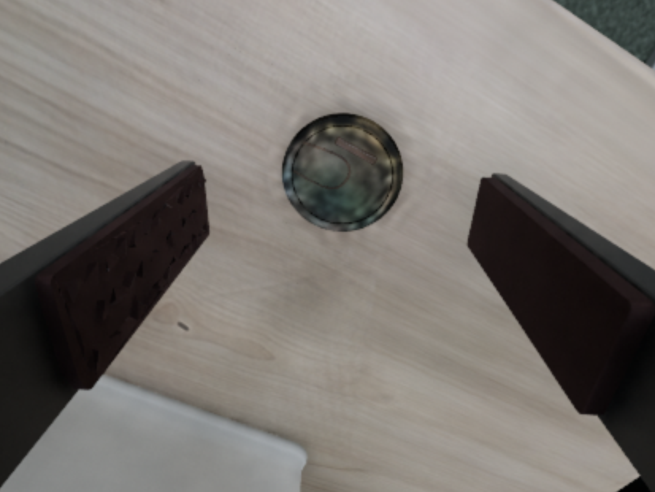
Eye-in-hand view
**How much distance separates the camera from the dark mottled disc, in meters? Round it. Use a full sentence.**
The depth of the dark mottled disc is 0.15 m.

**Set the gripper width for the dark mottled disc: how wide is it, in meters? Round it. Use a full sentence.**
From the image, the width of the dark mottled disc is estimated at 0.05 m.

